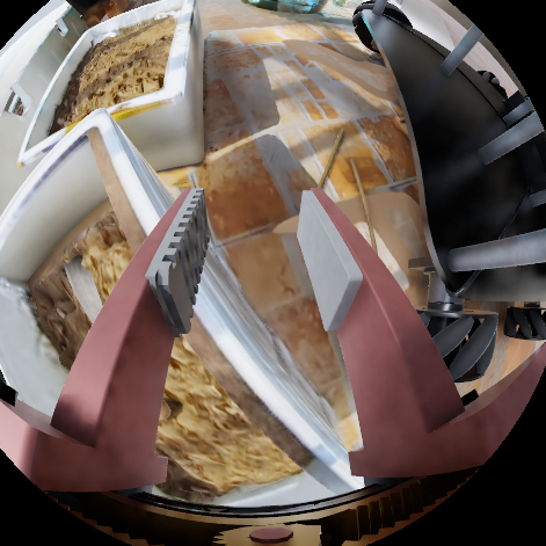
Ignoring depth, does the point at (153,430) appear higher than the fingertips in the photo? no
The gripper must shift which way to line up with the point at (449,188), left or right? right
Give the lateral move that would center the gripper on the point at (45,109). 31.3 cm to the left
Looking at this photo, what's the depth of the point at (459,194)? 14.2 cm
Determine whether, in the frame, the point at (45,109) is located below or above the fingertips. above
